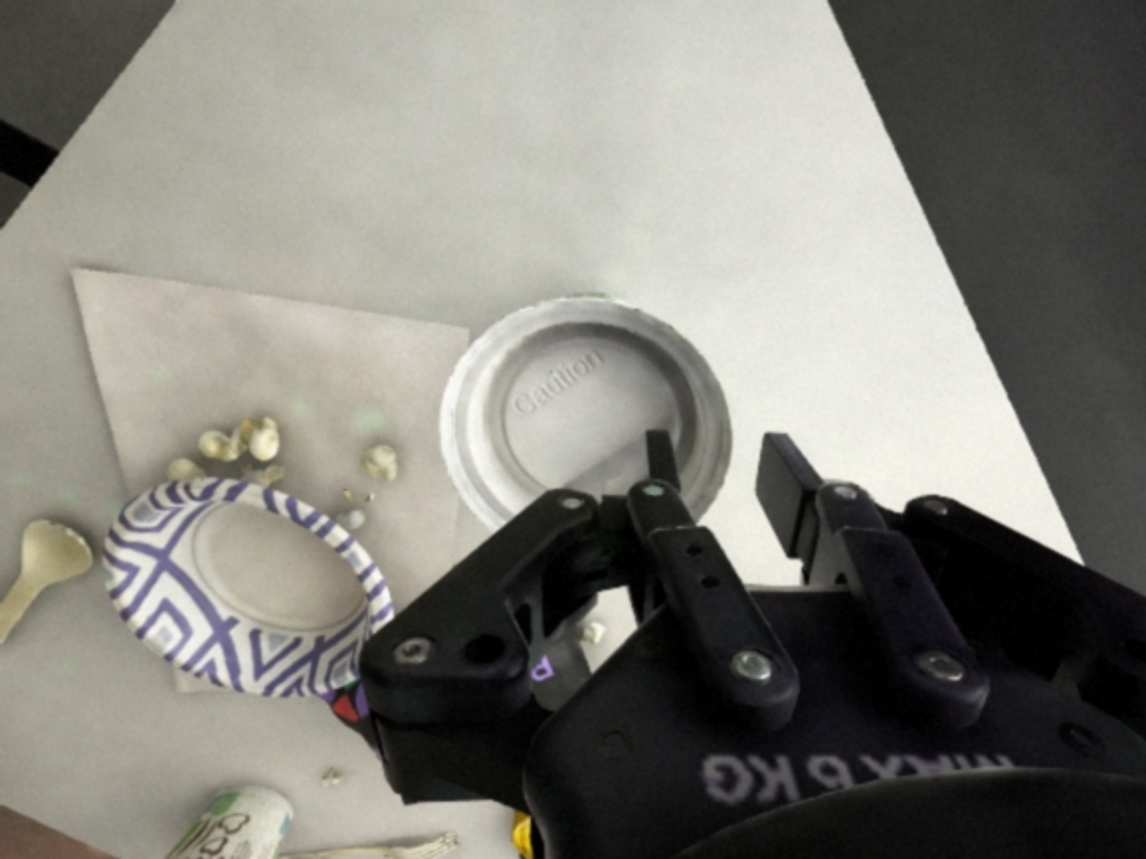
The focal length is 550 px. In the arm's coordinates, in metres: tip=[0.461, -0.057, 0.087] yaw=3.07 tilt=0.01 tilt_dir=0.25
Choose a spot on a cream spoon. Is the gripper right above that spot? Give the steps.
Cream spoon: at (44, 565)
Where the gripper would land: (705, 444)
Error right in the image ≈ -0.365 m
Error up in the image ≈ -0.136 m
Image right, in the arm's axes = (cos(yaw), sin(yaw)) = (cos(3.07), sin(3.07)) = (-0.997, 0.072)
Image up, in the arm's axes = (-sin(yaw), cos(yaw)) = (-0.072, -0.997)
Move = error right * image right + error up * image up = -0.365 * (-0.997, 0.072) + (-0.136) * (-0.072, -0.997) = (0.374, 0.109) m
New position = tip + move = (0.461, -0.057) + (0.374, 0.109) = (0.835, 0.052) m
Distance to move = sqrt(0.374^2 + 0.109^2) = 0.390 m
Lined up (within 0.02 m)? 0.390 >= 0.02, so no
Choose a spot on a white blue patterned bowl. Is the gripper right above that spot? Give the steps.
White blue patterned bowl: at (204, 588)
Where the gripper would land: (705, 444)
Error right in the image ≈ -0.278 m
Error up in the image ≈ -0.152 m
Image right, in the arm's axes = (cos(yaw), sin(yaw)) = (cos(3.07), sin(3.07)) = (-0.997, 0.072)
Image up, in the arm's axes = (-sin(yaw), cos(yaw)) = (-0.072, -0.997)
Move = error right * image right + error up * image up = -0.278 * (-0.997, 0.072) + (-0.152) * (-0.072, -0.997) = (0.288, 0.132) m
New position = tip + move = (0.461, -0.057) + (0.288, 0.132) = (0.749, 0.075) m
Distance to move = sqrt(0.288^2 + 0.132^2) = 0.317 m
Lined up (within 0.02 m)? 0.317 >= 0.02, so no
